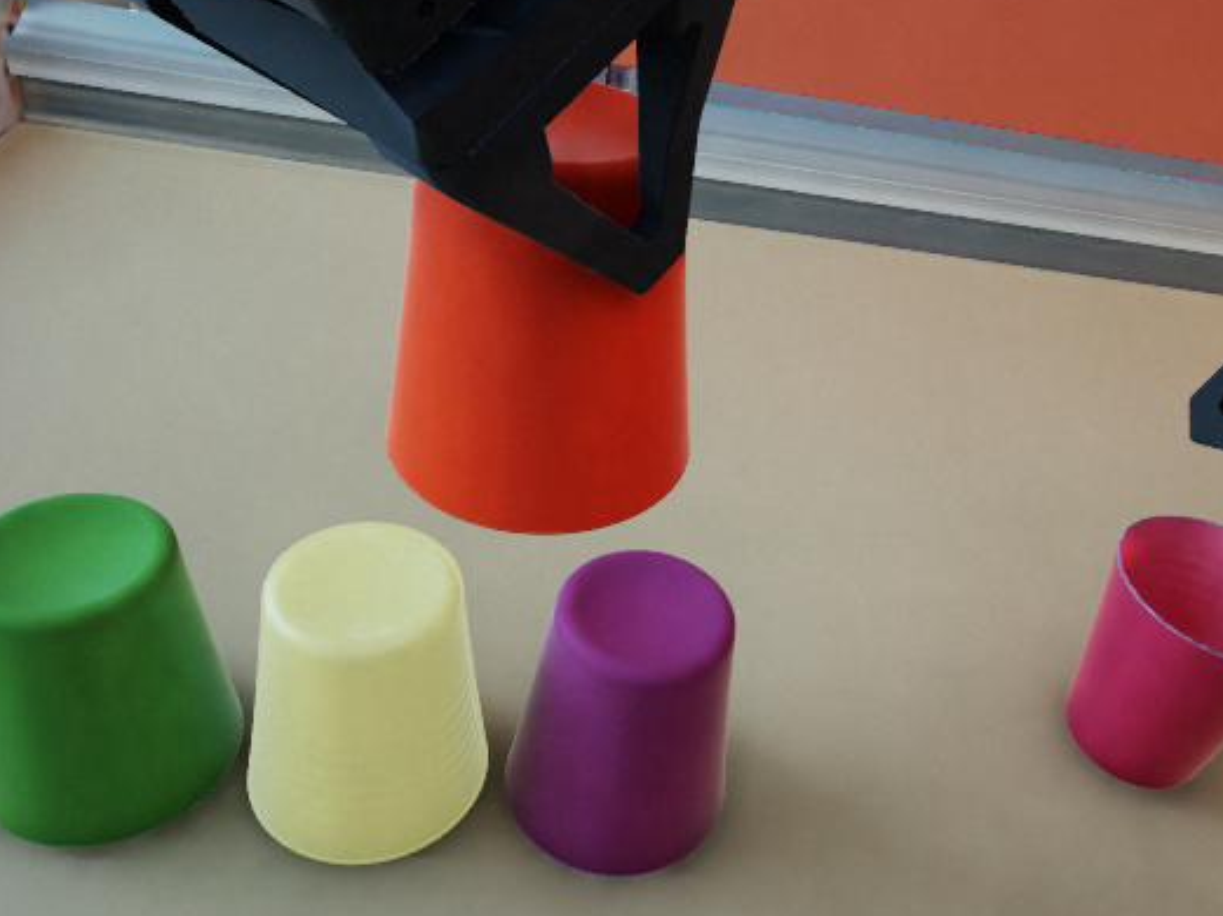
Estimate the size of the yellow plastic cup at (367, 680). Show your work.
Physical size: about 10.6 cm
Endpoints: (367, 522), (367, 864)
Size in pixels = 864 - 522 = 342 px
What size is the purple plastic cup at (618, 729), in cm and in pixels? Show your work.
Physical size: about 10.4 cm
Endpoints: (608, 875), (631, 550)
Size in pixels = sqrt((631 - 608)^2 + (875 - 550)^2) = 326 px
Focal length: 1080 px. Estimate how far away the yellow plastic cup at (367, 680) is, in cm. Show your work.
Depth = focal length * physical size / size in pixels = 1080 * 10.6 / 342 = 33.5 cm
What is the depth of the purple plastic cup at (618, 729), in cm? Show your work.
Depth = focal length * physical size / size in pixels = 1080 * 10.4 / 326 = 34.5 cm
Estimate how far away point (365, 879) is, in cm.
33.3
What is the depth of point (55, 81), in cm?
68.4
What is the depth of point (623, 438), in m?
0.244
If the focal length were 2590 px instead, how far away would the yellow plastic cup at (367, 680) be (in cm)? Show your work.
Depth = focal length * physical size / size in pixels = 2590 * 10.6 / 342 = 80.3 cm
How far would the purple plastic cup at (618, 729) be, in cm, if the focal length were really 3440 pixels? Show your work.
Depth = focal length * physical size / size in pixels = 3440 * 10.4 / 326 = 109.7 cm
